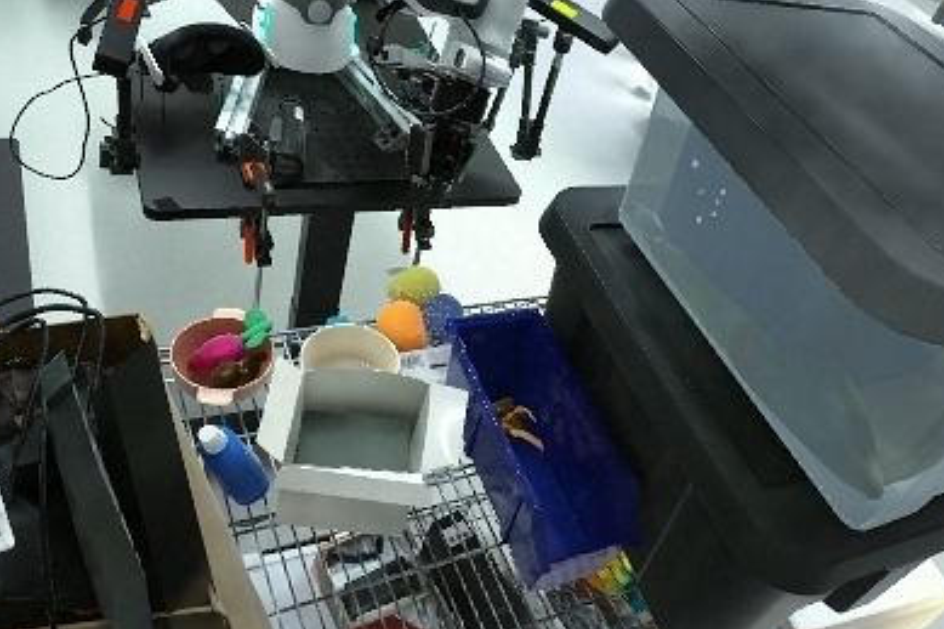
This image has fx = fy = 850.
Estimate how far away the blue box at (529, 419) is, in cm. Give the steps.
Actual size ≈ 34.1 cm
Opposite edges: (485, 315), (595, 572)
Size in the image = √((595 − 485)² + (572 − 315)²) = 280 px
Distance from the camera = focal length × actual size / size in the image = 850 × 34.1 / 280 = 103.5 cm
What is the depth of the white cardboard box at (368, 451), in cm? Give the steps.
Actual size ≈ 20.4 cm
Opposite edges: (257, 438), (458, 463)
Size in the image = √((458 − 257)² + (463 − 438)²) = 203 px
Distance from the camera = focal length × actual size / size in the image = 850 × 20.4 / 203 = 85.4 cm
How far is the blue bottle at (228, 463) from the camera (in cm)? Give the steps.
Actual size ≈ 4.8 cm
Opposite edges: (213, 474), (252, 449)
Size in the image = √((252 − 213)² + (474 − 449)²) = 46 px
Distance from the camera = focal length × actual size / size in the image = 850 × 4.8 / 46 = 88.7 cm
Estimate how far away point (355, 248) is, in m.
2.402
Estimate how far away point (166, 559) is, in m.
0.665
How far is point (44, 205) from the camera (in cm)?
218.1
